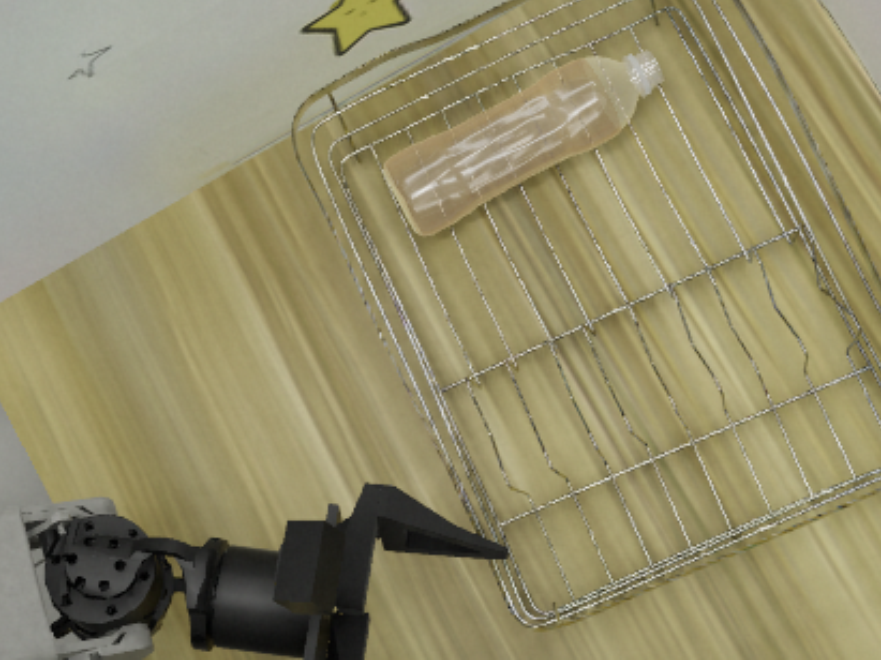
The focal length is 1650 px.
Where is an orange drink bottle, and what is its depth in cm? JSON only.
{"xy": [543, 136], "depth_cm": 114.1}
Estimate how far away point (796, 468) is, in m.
1.144
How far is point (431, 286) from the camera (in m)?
1.184
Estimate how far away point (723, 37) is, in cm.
124.0
